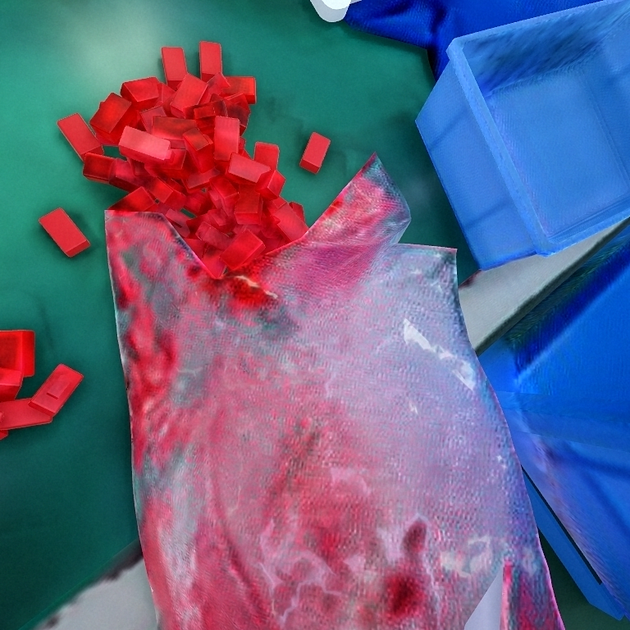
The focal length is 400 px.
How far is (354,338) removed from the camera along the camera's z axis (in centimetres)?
16.1

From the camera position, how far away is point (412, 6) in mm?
278

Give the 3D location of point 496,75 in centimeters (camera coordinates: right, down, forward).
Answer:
(12.4, -16.3, 26.9)

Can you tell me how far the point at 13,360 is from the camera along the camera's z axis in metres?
0.175

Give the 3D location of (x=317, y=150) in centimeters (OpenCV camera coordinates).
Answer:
(0.1, -9.9, 23.7)

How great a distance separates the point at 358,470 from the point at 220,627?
8.1cm

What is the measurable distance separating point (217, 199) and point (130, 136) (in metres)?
0.048

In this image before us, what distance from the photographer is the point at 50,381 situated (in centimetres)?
17.9

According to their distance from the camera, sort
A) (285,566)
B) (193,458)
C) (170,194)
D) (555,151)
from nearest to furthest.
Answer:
(285,566)
(193,458)
(170,194)
(555,151)

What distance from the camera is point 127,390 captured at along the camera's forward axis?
0.618 ft

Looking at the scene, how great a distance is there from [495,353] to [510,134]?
16.1cm

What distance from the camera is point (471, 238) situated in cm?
26.1

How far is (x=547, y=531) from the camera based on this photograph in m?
0.262

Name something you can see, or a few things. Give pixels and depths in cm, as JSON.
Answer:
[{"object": "red rectangular block", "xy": [75, 126], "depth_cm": 20.1}]

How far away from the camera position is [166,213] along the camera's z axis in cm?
20.2

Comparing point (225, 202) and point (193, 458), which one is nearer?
point (193, 458)

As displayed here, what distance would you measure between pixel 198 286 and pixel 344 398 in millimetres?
78

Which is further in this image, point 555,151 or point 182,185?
point 555,151
